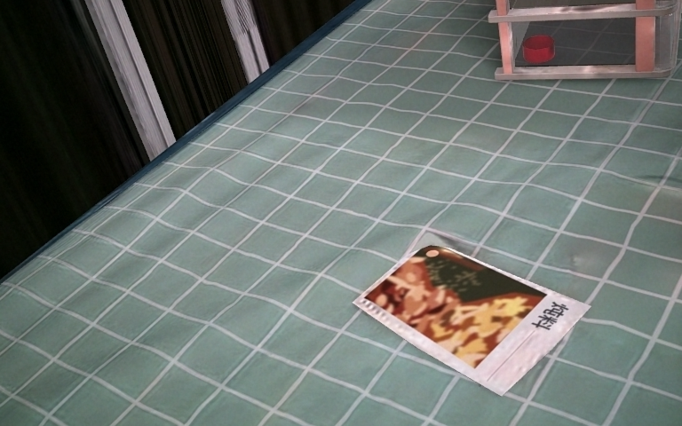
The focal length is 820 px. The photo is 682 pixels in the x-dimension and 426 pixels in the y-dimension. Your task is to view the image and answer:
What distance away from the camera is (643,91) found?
73.9 cm

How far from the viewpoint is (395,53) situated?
0.904 metres

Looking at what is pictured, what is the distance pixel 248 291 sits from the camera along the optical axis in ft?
2.075

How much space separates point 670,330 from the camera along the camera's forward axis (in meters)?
0.517

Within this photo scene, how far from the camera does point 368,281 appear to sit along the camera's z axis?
0.613 meters

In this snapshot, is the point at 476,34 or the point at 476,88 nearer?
the point at 476,88

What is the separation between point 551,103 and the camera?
757mm

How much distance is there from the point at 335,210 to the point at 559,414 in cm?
27.7

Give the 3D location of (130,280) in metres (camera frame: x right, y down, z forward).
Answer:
(-0.173, 0.055, 0.674)

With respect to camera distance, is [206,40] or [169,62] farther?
[206,40]

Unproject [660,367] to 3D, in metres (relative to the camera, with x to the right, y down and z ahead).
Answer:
(0.192, 0.093, 0.495)

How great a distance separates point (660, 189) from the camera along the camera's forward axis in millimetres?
628

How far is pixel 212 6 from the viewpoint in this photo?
144.0 cm

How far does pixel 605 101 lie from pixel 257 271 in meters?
0.349

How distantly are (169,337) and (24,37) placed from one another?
1.235 ft

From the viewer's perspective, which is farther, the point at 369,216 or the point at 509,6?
the point at 509,6

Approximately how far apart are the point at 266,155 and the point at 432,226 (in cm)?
21.4

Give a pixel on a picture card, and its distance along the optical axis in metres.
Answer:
[455,309], 0.568 metres
